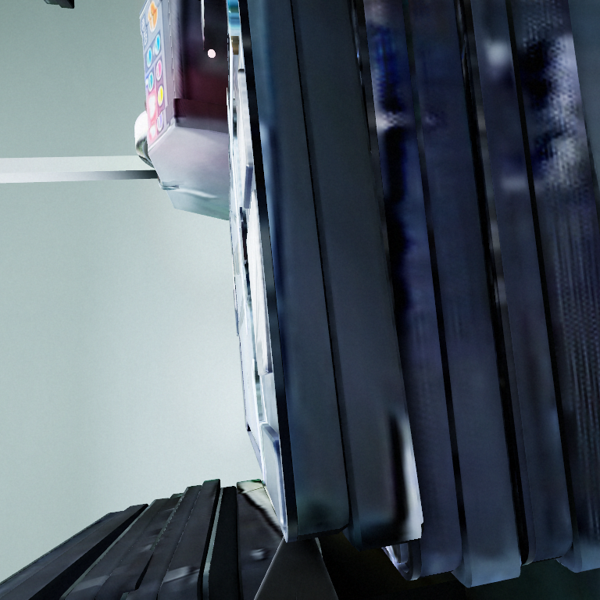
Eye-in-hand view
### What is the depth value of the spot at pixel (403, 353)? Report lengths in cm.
10.0 centimeters

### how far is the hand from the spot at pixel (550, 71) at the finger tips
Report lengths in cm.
13.3 centimeters

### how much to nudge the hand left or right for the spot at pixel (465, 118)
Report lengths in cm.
4.0 centimeters right

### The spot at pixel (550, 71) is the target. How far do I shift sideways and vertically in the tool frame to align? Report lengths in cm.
6.3 centimeters right / 11.0 centimeters up

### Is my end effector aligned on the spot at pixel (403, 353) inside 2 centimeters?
No

